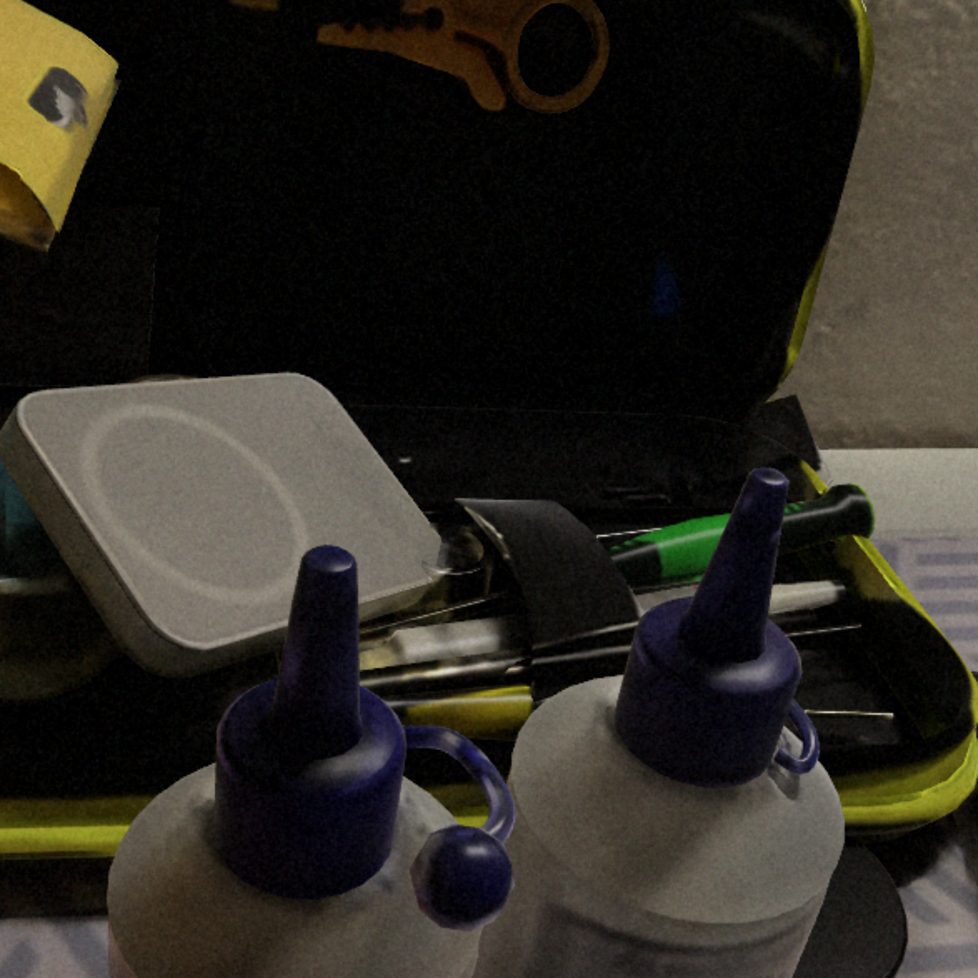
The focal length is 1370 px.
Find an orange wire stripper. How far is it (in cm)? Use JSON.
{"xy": [474, 47], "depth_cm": 35.9}
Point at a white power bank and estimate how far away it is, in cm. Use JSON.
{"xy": [144, 464], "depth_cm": 30.8}
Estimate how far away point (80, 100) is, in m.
0.299
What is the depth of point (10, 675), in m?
0.306
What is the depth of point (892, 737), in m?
0.341
